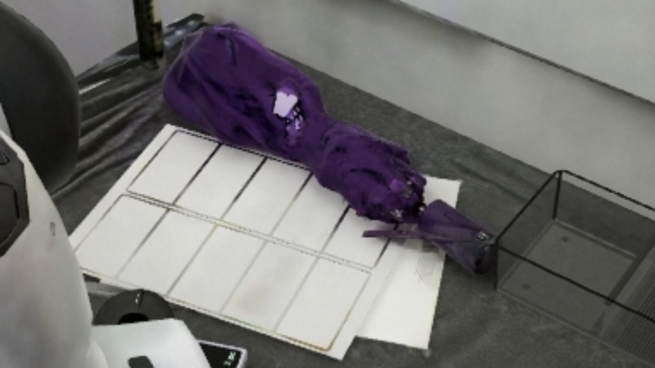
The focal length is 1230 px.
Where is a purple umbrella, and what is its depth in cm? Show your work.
Location: (236, 88)
Opposite edges: (180, 49), (485, 273)
Size in the image = sqrt((485 - 180)^2 + (273 - 49)^2) = 378 px
Real size: about 37.0 cm
Distance from the camera = focal length * real size / size in the image = 1230 * 37.0 / 378 = 120.4 cm
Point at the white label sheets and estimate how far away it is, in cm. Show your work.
Location: (227, 263)
Opposite edges: (109, 190), (383, 283)
Size in the image = sqrt((383 - 109)^2 + (283 - 190)^2) = 289 px
Real size: about 27.9 cm
Distance from the camera = focal length * real size / size in the image = 1230 * 27.9 / 289 = 118.7 cm
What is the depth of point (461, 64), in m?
1.22
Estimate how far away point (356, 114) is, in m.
1.28
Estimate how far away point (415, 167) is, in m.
1.22
